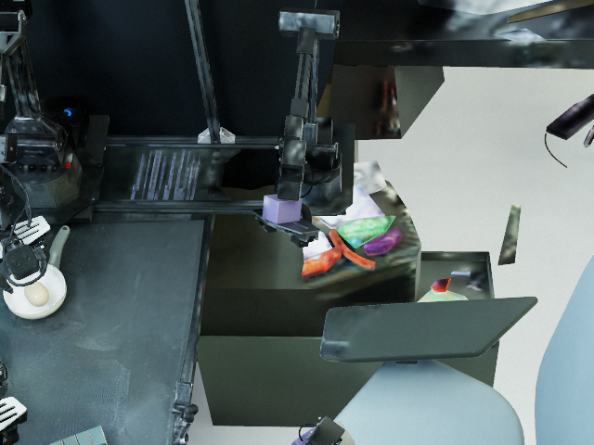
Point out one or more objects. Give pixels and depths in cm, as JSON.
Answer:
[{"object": "purple toy", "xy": [381, 240], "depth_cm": 247.1}, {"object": "green toy", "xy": [351, 232], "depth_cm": 248.8}, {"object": "toy egg", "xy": [32, 293], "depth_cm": 218.1}, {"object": "orange toy", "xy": [326, 262], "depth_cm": 244.0}]

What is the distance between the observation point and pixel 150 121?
2.480 metres

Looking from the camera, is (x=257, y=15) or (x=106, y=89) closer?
(x=257, y=15)

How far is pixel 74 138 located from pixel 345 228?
585 millimetres

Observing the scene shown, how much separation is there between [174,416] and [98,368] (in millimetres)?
174

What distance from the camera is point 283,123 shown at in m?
2.422

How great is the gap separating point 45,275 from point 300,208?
1.696ft

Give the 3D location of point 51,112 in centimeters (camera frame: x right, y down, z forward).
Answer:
(-49.4, -22.1, 240.6)

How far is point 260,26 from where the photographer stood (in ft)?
7.485

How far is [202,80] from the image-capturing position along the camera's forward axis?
2.269 m

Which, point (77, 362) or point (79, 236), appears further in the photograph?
point (79, 236)

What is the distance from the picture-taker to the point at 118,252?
2.279m

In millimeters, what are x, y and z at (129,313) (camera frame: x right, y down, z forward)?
(-307, 168, 2191)

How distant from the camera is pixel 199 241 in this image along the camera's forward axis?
228.4 cm

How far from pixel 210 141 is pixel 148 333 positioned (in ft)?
1.468

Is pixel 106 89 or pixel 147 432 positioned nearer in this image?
pixel 147 432

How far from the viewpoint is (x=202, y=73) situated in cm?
226.3

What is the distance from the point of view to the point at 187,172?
7.848 ft
